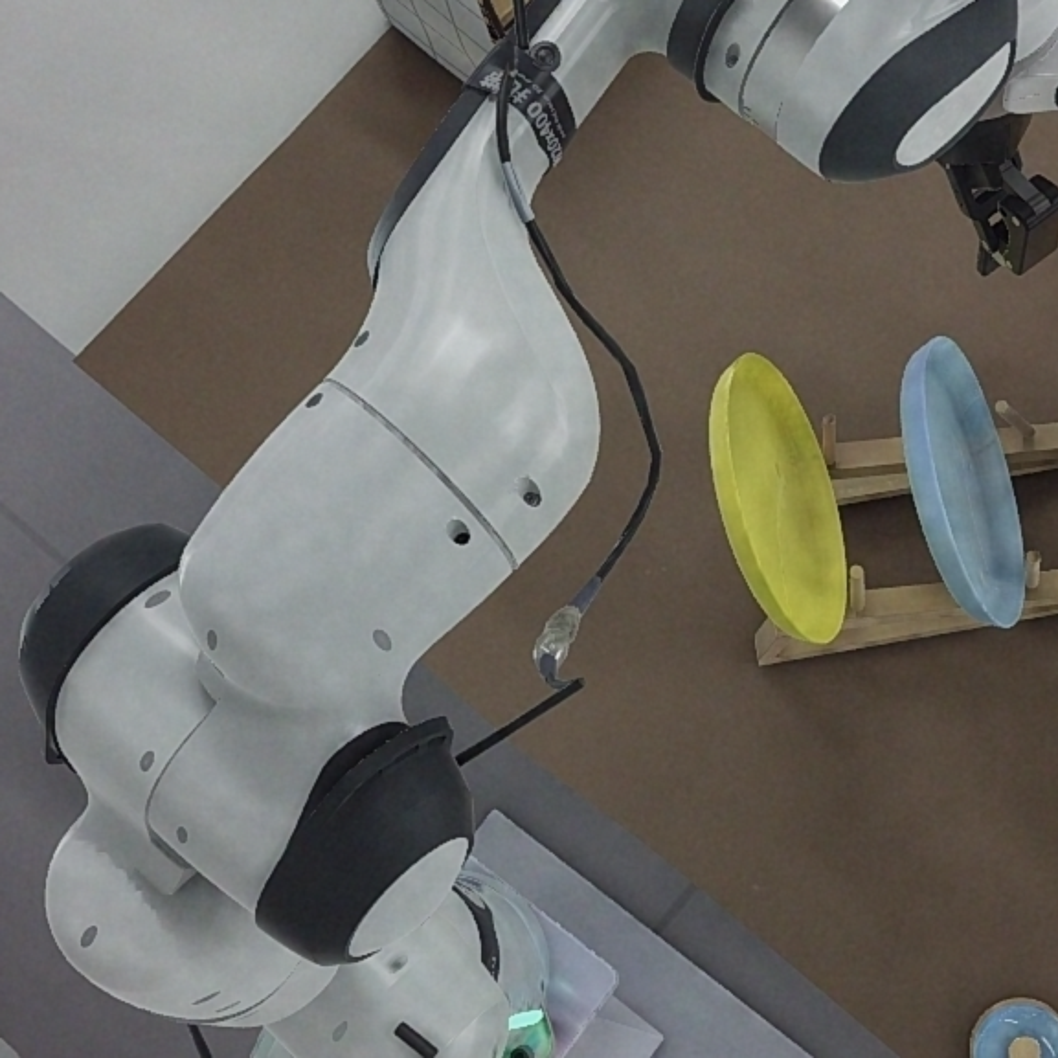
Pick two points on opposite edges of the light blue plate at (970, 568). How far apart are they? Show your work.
Actual size: about 17.5 cm
Edge pixels: (926, 343), (996, 626)
Size in pixels = sqrt((996 - 926)^2 + (626 - 343)^2) = 292 px
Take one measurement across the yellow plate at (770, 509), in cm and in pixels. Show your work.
Actual size: about 17.9 cm
Edge pixels: (740, 356), (812, 642)
Size in pixels = sqrt((812 - 740)^2 + (642 - 356)^2) = 295 px
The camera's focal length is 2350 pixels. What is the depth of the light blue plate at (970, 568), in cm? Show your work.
Distance = focal length * actual size / size in pixels = 2350 * 17.5 / 292 = 140.8 cm
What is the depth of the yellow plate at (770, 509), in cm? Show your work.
Distance = focal length * actual size / size in pixels = 2350 * 17.9 / 295 = 142.6 cm
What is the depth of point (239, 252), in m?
1.684
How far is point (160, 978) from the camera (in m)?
1.029
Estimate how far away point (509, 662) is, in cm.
158.4
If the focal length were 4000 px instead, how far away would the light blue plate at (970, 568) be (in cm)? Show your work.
Distance = focal length * actual size / size in pixels = 4000 * 17.5 / 292 = 239.7 cm
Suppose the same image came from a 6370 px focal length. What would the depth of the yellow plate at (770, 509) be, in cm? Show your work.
Distance = focal length * actual size / size in pixels = 6370 * 17.9 / 295 = 386.5 cm
